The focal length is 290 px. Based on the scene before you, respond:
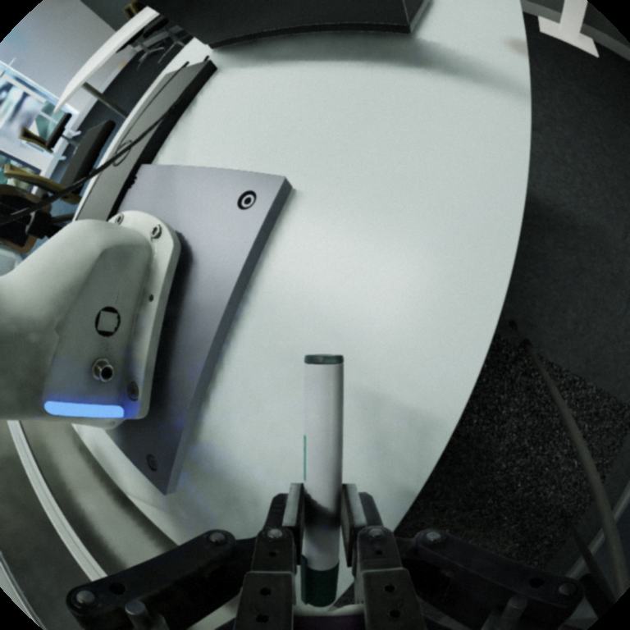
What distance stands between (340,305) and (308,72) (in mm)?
267

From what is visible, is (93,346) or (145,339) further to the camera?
(145,339)

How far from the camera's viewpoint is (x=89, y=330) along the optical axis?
0.533 ft

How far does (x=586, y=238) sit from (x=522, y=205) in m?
0.991

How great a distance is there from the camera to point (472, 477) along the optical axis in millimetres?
713

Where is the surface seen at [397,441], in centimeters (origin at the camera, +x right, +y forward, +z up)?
(5.4, 17.0, -8.3)

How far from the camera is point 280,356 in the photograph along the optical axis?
0.203 meters

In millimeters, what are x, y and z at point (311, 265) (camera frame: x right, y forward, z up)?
(-3, 205, 36)

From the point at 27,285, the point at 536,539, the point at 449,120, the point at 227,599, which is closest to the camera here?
the point at 227,599

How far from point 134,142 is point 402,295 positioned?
0.302m

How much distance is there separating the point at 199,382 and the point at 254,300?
7.7cm

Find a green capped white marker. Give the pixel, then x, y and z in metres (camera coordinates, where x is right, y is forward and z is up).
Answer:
[325, 510], at (0.004, 0.104, -0.085)

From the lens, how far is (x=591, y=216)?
0.669 metres

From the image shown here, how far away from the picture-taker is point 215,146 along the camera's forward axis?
0.258 metres

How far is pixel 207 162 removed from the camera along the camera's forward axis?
0.257 meters

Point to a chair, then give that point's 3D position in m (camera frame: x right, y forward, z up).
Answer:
(85,162), at (-1.146, 0.965, 0.760)

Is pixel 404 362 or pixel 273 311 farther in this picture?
pixel 273 311

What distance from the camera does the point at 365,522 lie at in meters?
0.083

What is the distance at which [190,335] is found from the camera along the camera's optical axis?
0.212 meters
